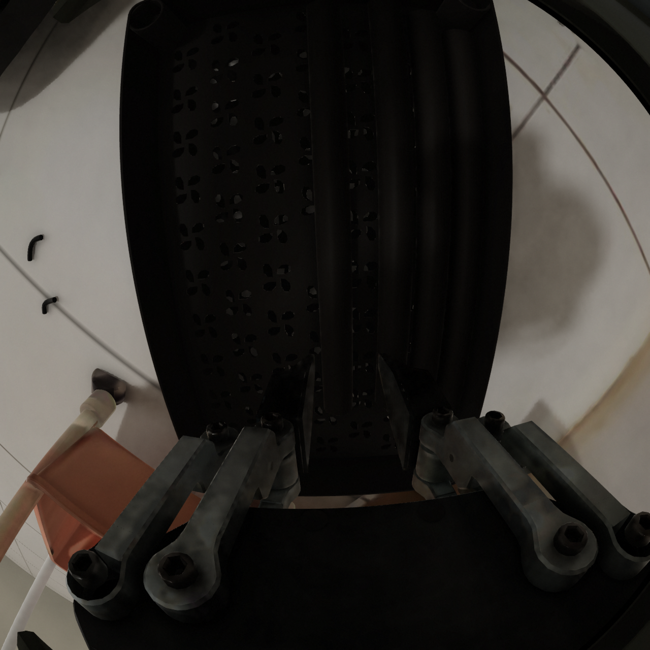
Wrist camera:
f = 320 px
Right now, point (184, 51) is 20.3 centimeters from the gripper tips.
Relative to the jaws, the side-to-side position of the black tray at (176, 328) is 10.5 centimeters to the left.
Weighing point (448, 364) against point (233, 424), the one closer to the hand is point (448, 364).
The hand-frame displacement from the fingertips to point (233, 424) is 8.7 centimeters to the left, 9.7 centimeters down and 8.4 centimeters forward.
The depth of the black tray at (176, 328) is 18.9 centimeters.
